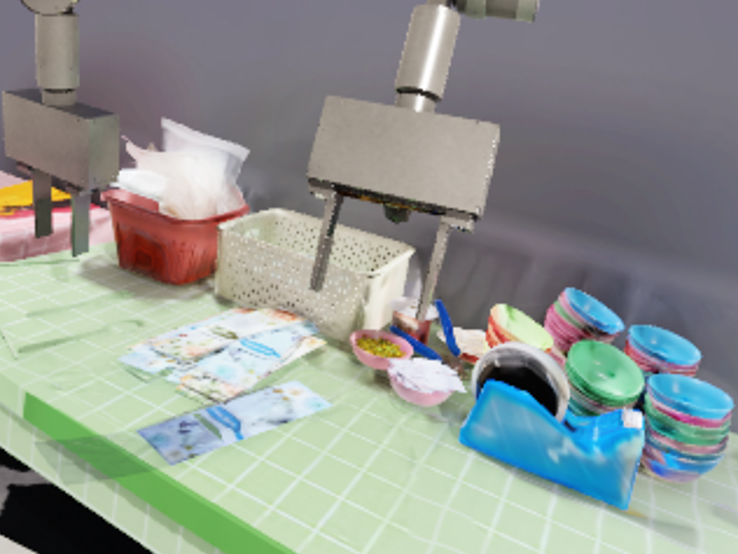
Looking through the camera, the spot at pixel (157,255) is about 96.4 cm away.
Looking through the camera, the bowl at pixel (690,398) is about 77.7 cm away.
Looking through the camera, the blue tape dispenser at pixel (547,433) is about 71.0 cm away.
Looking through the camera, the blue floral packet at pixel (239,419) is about 66.6 cm away.
